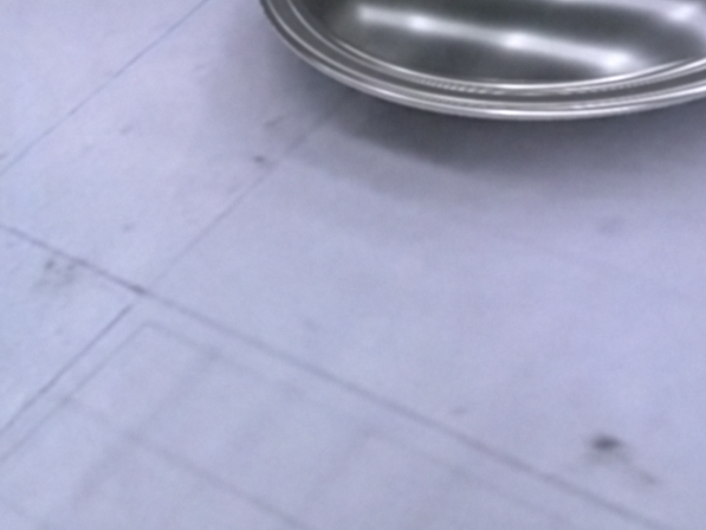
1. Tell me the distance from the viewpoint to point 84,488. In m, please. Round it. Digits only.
0.23
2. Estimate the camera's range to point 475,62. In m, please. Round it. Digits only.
0.26
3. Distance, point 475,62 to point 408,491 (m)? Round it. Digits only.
0.09
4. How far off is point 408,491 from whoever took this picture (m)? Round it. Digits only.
0.22
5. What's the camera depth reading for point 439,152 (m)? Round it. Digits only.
0.28
